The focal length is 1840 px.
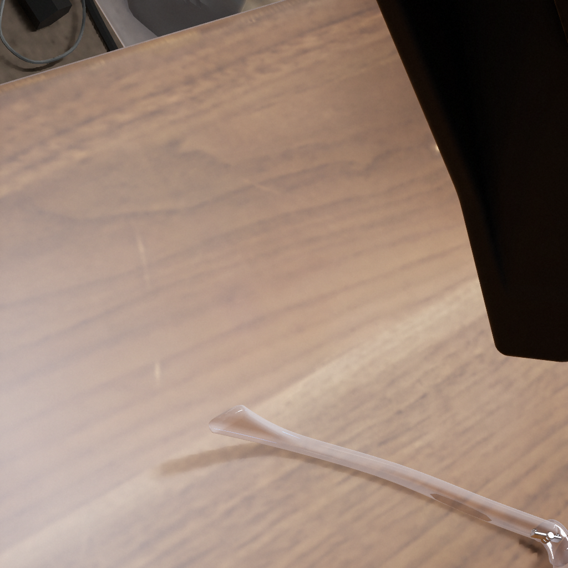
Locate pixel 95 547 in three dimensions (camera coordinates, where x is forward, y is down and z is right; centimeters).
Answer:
(44.4, 6.4, -4.5)

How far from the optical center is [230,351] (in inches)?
19.88

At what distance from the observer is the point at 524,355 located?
0.27 metres

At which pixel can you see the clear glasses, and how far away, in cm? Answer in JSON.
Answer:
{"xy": [259, 427], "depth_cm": 47.4}

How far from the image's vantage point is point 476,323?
0.58m

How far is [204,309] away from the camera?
0.51 metres

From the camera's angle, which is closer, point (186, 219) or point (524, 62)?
point (524, 62)

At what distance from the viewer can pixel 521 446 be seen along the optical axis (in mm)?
573

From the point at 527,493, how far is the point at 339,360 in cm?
7.8

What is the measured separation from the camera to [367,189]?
579 millimetres

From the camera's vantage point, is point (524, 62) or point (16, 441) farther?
point (16, 441)

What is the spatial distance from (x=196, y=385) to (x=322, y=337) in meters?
0.06

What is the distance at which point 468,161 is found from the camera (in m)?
0.25

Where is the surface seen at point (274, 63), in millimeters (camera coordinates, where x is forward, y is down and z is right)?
(576, -69, -3)

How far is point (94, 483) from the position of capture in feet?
1.48

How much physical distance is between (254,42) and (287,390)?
122 mm

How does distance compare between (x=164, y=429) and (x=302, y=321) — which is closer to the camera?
(x=164, y=429)

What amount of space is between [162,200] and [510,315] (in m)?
0.26
